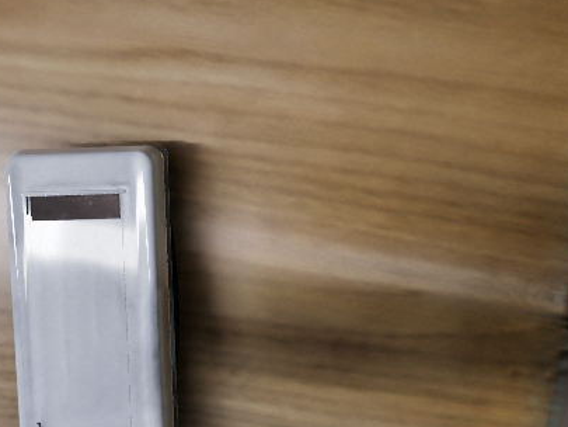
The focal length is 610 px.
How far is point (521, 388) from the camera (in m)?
0.224
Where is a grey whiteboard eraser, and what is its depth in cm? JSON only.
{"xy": [62, 198], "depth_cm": 19.6}
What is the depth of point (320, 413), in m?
0.228
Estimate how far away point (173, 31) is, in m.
0.219
